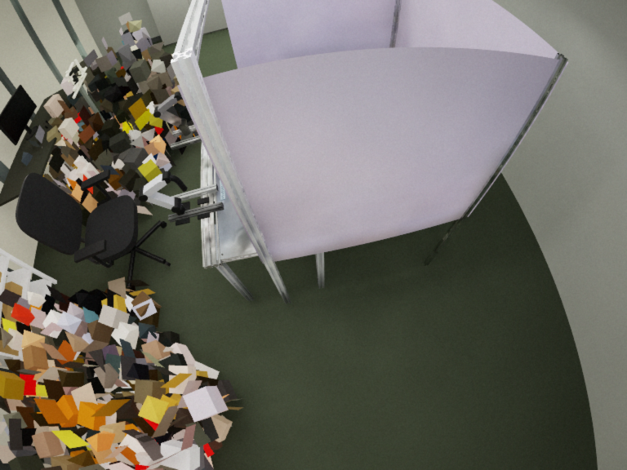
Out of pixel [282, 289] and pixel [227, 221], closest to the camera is pixel [227, 221].
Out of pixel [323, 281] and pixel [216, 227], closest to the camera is pixel [216, 227].
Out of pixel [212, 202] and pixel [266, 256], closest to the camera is pixel [266, 256].
